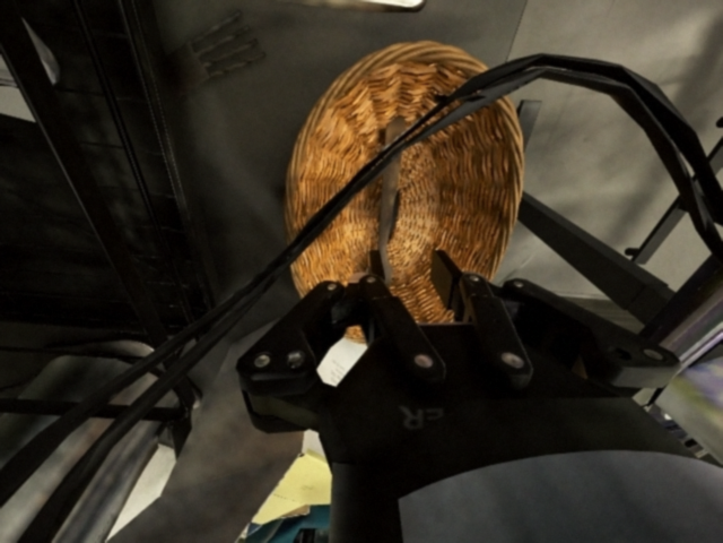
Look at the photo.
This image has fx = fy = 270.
If I'm looking through this camera, how far away is the black dish rack @ column 72, row 163?
Around 0.095 meters.
Estimate the extra distance from the camera to the surface at column 434, row 312 compared with the surface at column 44, row 76.
The gap is 0.168 meters.
distance camera the surface at column 311, row 44
Around 0.171 meters.
From the camera, how far is the surface at column 221, row 32?
The surface at column 221, row 32 sits about 0.167 meters away.
camera to the surface at column 392, row 18 distance pls
0.164 meters or so.
camera to the surface at column 15, row 451 distance pls
Approximately 0.240 meters.
